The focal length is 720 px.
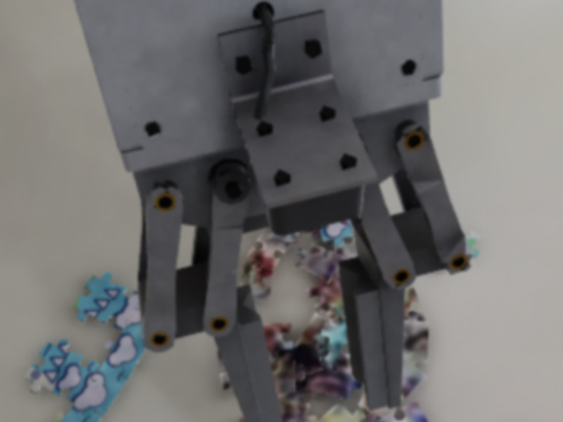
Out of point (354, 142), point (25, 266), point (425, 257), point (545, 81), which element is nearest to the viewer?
point (354, 142)

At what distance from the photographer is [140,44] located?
0.571ft

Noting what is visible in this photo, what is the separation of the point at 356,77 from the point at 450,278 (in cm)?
18.5

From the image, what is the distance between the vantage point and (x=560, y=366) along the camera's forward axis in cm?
32.5

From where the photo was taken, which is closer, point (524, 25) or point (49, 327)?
point (49, 327)

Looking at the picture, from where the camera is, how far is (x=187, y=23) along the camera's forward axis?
6.86 inches

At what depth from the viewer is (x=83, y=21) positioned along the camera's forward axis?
0.17 m

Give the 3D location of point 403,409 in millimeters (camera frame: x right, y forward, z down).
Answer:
(52, 310, 86)

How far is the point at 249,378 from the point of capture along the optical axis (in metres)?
0.24

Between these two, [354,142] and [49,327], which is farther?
[49,327]

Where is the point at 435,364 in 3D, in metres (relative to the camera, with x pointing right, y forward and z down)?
(0.070, 0.327, 0.070)

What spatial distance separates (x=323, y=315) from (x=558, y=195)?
14.0 centimetres

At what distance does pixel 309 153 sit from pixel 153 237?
0.06m

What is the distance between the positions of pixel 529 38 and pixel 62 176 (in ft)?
0.94

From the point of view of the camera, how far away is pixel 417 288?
0.35 metres

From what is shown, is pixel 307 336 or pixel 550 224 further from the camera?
pixel 550 224

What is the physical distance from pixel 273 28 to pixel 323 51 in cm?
1.7

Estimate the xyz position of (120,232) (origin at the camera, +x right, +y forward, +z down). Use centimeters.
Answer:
(-8.4, 37.0, 1.1)

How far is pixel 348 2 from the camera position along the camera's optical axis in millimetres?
181

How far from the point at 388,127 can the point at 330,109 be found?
3.7 centimetres

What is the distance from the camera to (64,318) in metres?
0.34

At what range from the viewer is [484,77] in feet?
1.40

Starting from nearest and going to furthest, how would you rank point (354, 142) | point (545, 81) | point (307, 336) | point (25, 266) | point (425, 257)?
point (354, 142)
point (425, 257)
point (307, 336)
point (25, 266)
point (545, 81)
